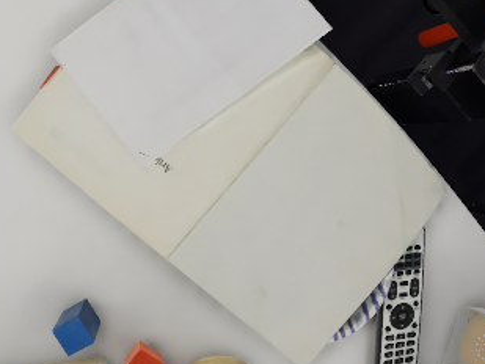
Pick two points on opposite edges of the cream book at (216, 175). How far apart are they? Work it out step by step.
Physical size ≈ 23.9 cm
Opposite edges: (155, 250), (320, 50)
Apparent size = √((320 - 155)² + (250 - 50)²) = 259 px
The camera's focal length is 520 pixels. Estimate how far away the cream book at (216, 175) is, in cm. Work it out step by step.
Distance from the camera = focal length · physical size / apparent size = 520 · 23.9 / 259 = 48.0 cm
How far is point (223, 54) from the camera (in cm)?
44.1
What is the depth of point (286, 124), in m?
0.46
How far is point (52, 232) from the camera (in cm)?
50.5
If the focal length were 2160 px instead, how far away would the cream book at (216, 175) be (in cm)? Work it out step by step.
Distance from the camera = focal length · physical size / apparent size = 2160 · 23.9 / 259 = 199.3 cm
